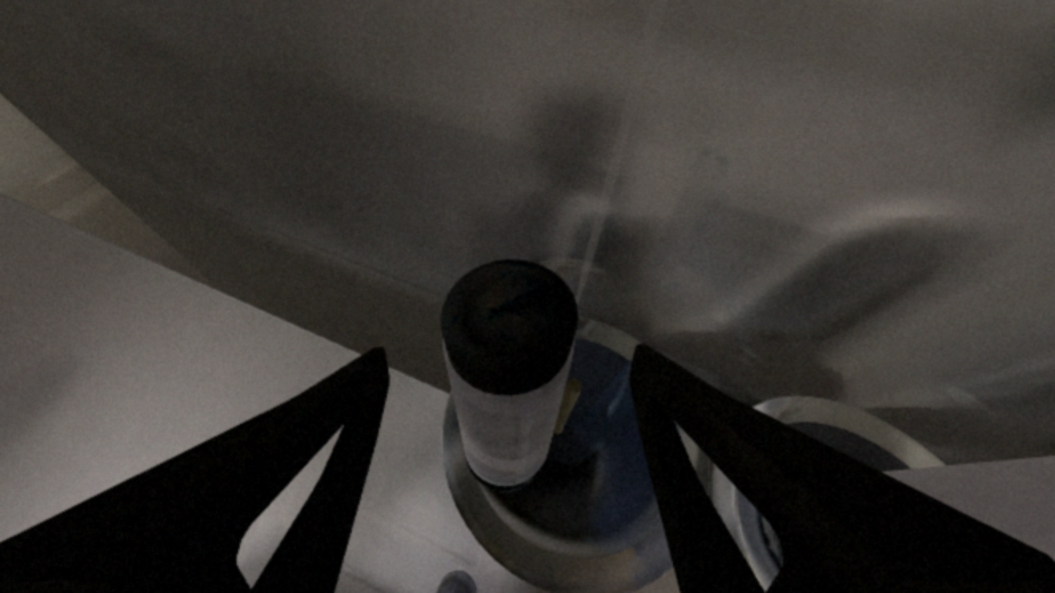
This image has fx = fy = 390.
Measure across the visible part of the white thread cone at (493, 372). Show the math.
True size ≈ 3.3 cm
Endpoints: (446, 366), (565, 383)
Apparent size = √((565 − 446)² + (383 − 366)²) = 120 px
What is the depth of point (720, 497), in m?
0.19
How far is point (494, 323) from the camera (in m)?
0.10
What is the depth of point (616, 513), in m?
0.18
